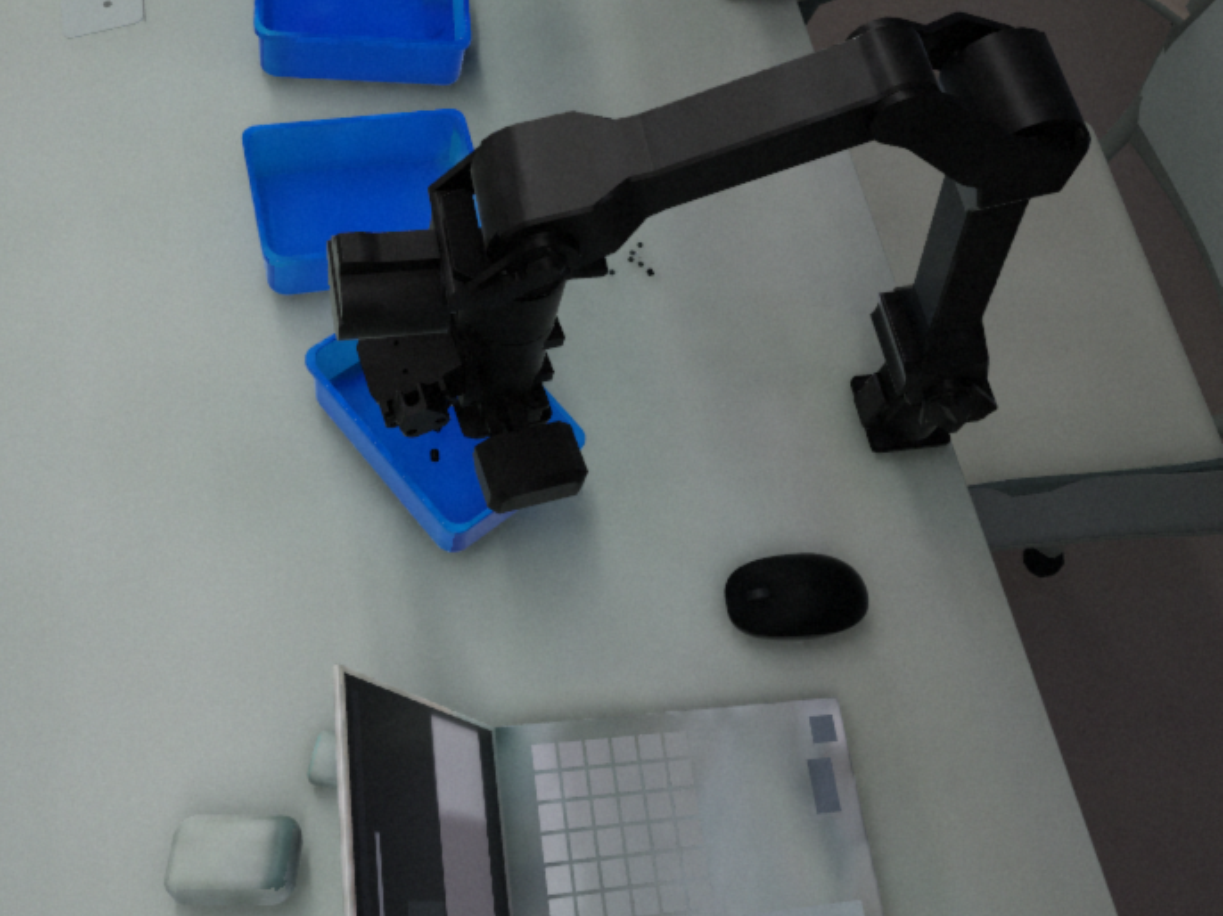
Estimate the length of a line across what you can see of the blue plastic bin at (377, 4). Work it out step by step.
Real size ≈ 17.0 cm
Edge pixels: (255, 2), (468, 7)
Size in pixels = √((468 - 255)² + (7 - 2)²) = 213 px
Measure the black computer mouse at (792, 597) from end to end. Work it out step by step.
Real size ≈ 9.8 cm
Edge pixels: (726, 597), (868, 597)
Size in pixels = 868 - 726 = 142 px
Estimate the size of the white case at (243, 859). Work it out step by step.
Real size ≈ 7.4 cm
Edge pixels: (167, 859), (299, 859)
Size in pixels = 299 - 167 = 132 px
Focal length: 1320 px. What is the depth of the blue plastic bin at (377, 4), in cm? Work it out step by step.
Distance from the camera = focal length · real size / size in pixels = 1320 · 17.0 / 213 = 105.4 cm
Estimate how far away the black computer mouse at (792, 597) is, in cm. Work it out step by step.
Distance from the camera = focal length · real size / size in pixels = 1320 · 9.8 / 142 = 91.1 cm
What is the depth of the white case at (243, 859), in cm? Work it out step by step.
Distance from the camera = focal length · real size / size in pixels = 1320 · 7.4 / 132 = 74.0 cm
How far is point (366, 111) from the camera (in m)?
1.071
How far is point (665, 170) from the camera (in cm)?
64.3
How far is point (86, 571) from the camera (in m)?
0.867
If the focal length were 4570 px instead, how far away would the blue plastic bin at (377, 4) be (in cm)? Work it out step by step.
Distance from the camera = focal length · real size / size in pixels = 4570 · 17.0 / 213 = 364.7 cm
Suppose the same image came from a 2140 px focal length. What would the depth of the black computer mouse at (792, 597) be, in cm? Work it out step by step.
Distance from the camera = focal length · real size / size in pixels = 2140 · 9.8 / 142 = 147.7 cm
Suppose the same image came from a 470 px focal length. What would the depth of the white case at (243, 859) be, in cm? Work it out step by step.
Distance from the camera = focal length · real size / size in pixels = 470 · 7.4 / 132 = 26.3 cm
